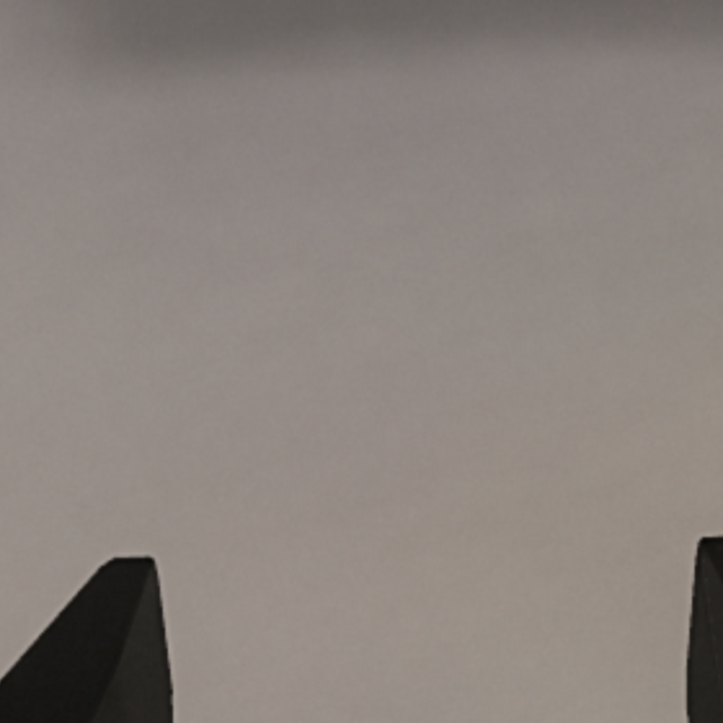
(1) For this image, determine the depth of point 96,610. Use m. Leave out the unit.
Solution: 0.104
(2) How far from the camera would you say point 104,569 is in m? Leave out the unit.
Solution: 0.111
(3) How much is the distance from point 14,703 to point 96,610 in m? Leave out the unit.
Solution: 0.013
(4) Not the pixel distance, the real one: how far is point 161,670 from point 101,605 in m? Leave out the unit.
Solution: 0.012
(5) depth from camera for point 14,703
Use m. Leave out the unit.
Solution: 0.092
